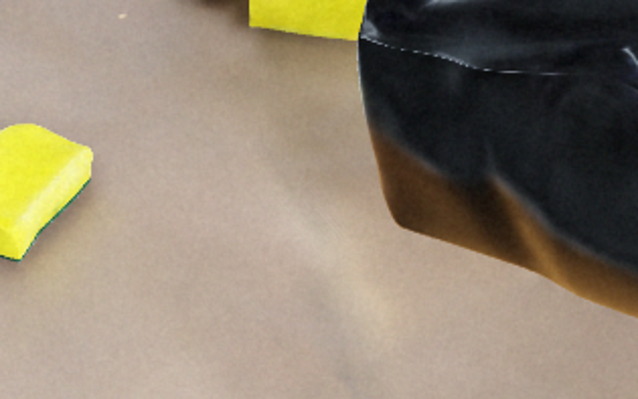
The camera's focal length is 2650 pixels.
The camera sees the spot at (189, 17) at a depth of 143 centimeters.
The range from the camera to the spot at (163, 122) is 137 centimeters.
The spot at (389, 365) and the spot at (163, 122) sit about 21 centimeters from each other.
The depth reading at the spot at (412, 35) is 110 centimeters.
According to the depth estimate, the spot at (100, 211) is 132 centimeters from the camera.
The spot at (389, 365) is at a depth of 123 centimeters.
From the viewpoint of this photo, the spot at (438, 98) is 108 centimeters away.
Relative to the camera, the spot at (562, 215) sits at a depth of 104 centimeters.
